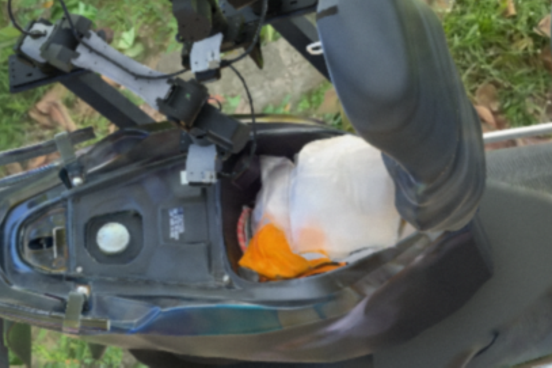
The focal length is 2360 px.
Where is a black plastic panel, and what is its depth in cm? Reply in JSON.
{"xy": [162, 189], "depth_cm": 447.9}
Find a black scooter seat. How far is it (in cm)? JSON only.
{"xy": [384, 52], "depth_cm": 377.8}
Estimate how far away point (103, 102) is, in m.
4.779
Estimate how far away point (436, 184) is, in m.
4.007
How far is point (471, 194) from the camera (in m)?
4.181
